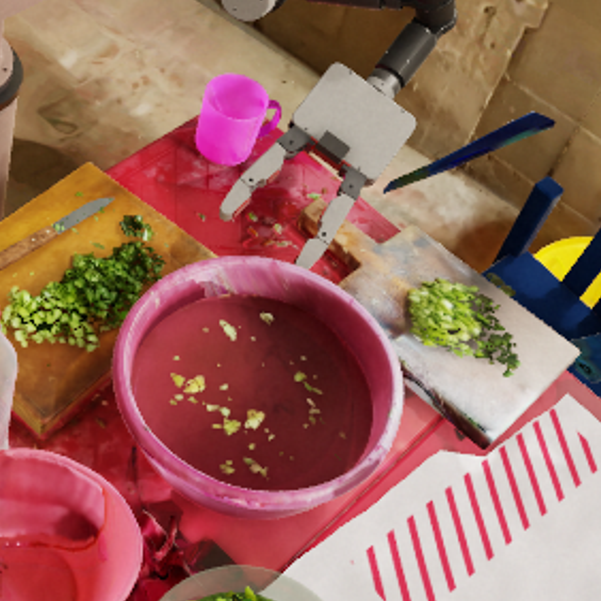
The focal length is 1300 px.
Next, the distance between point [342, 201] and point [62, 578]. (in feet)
It's about 2.0 ft.
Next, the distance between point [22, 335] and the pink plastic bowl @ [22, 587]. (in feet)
It's about 1.0 ft.
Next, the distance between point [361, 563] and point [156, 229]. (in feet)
It's about 1.7 ft.
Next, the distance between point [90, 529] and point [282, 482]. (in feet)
It's about 0.8 ft.
